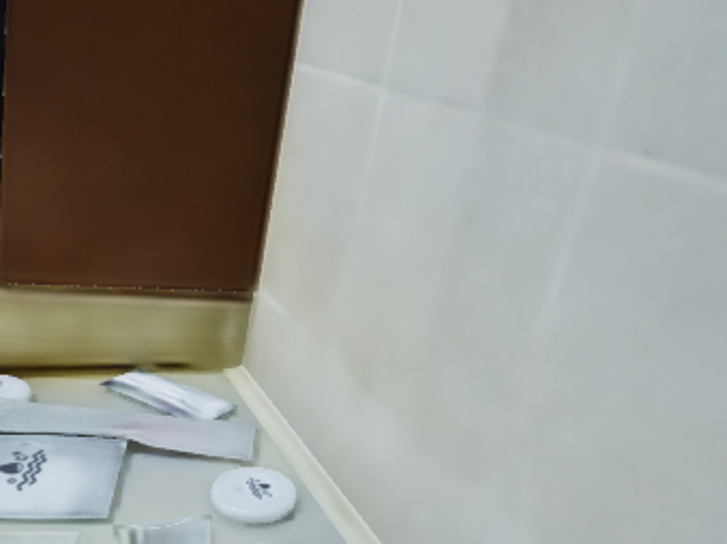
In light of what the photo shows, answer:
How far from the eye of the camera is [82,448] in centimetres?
37.1

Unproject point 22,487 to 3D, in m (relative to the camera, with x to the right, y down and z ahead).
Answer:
(-0.155, 0.102, 0.338)

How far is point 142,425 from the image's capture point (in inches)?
15.64

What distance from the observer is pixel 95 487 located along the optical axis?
34.6cm

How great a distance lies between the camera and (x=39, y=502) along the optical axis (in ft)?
1.09

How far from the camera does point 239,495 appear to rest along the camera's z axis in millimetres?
352

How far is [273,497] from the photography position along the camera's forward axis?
354mm

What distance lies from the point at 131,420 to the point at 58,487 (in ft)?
0.21

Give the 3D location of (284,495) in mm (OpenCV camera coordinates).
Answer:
(-40, 118, 358)

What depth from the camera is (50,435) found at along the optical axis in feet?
1.25

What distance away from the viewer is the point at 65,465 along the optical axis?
0.35 m

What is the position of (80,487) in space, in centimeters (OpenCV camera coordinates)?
(-13.3, 10.5, 34.4)

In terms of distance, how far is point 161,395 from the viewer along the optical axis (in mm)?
444

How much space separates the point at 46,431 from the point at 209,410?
0.296ft
